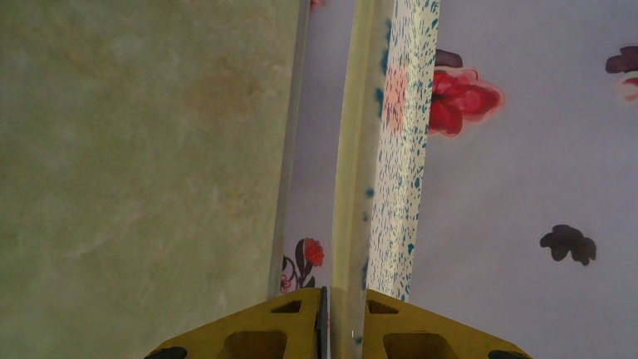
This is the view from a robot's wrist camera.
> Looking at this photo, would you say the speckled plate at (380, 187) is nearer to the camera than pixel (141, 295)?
Yep.
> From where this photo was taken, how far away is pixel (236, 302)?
13.2 inches.
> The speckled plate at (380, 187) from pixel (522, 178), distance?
11.5 inches.
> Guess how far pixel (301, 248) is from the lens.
17.3 inches.
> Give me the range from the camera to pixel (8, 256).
6.6 inches.
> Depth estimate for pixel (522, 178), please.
14.5 inches.
